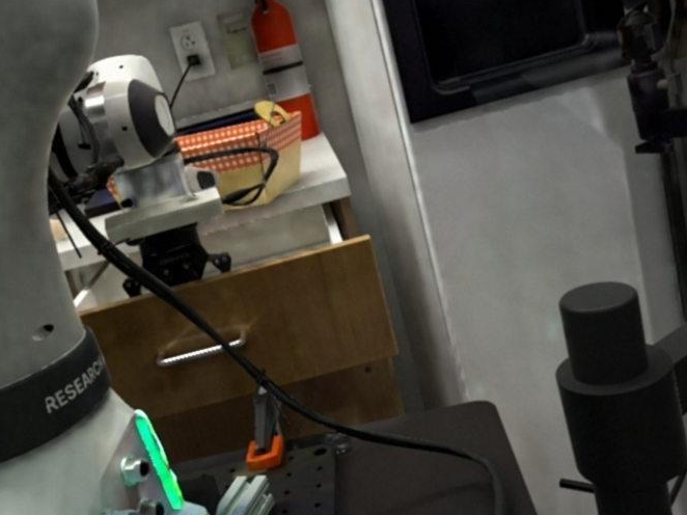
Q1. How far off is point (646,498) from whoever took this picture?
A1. 29.8cm

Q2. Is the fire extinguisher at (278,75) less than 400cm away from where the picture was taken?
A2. yes

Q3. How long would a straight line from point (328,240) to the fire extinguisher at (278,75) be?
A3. 38.7cm

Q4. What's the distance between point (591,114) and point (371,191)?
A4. 84.1cm

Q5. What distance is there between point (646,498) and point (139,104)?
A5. 66.6cm

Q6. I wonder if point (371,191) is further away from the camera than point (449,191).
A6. yes

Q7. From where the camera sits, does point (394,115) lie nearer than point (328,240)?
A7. yes

